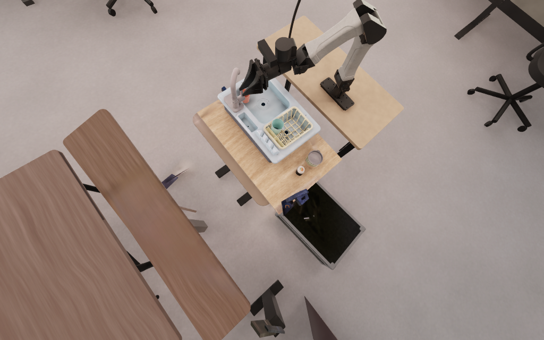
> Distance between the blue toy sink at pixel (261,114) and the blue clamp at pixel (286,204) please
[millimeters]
approx. 420 mm
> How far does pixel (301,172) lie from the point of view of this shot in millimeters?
approx. 848 mm
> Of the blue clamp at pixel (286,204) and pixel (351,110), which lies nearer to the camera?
the blue clamp at pixel (286,204)
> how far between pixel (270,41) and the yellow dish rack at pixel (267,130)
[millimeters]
approx. 604 mm
